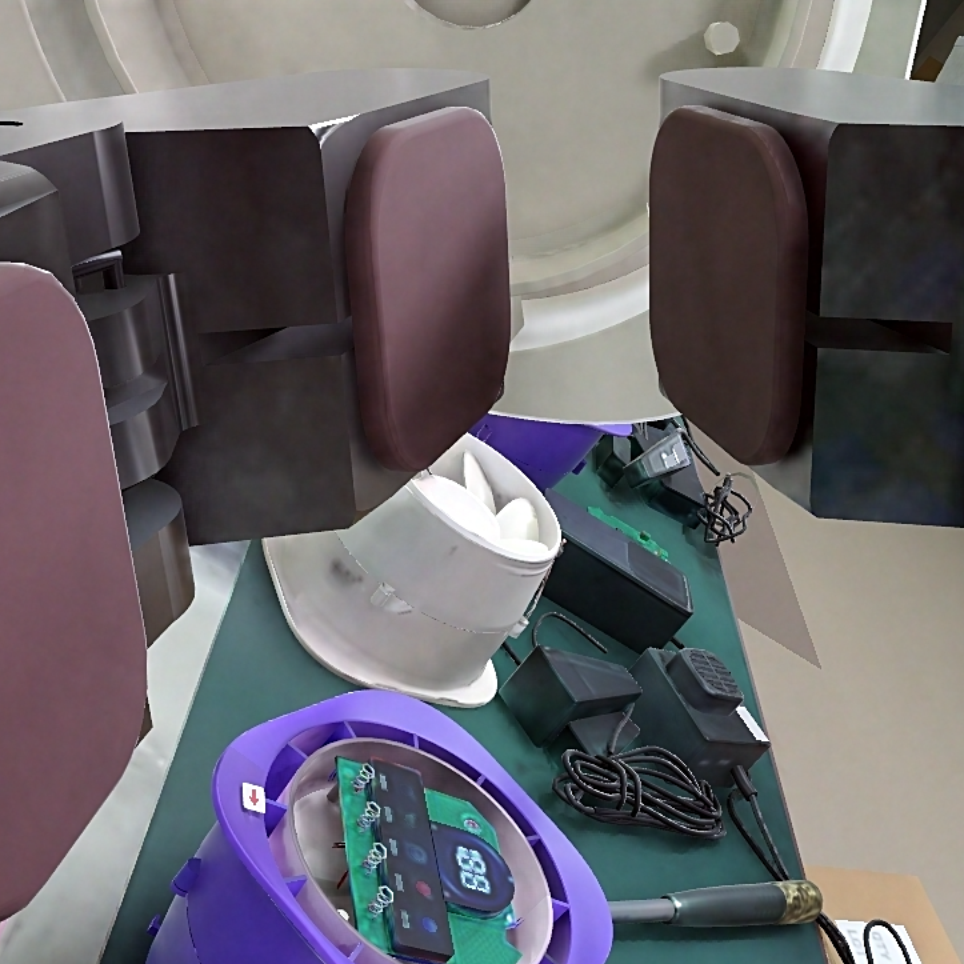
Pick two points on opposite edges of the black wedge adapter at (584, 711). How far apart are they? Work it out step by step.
Actual size ≈ 7.8 cm
Edges: (528, 655), (623, 750)
Size in the image = sqrt((623 - 528)^2 + (750 - 655)^2) = 134 px
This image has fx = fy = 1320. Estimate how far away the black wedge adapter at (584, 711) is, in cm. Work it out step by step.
Depth = focal length * actual size / size in the image = 1320 * 7.8 / 134 = 76.8 cm
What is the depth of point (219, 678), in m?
0.62
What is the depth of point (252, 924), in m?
0.41
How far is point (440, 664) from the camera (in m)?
0.70
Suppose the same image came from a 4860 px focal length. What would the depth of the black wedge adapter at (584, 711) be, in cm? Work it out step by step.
Depth = focal length * actual size / size in the image = 4860 * 7.8 / 134 = 282.9 cm
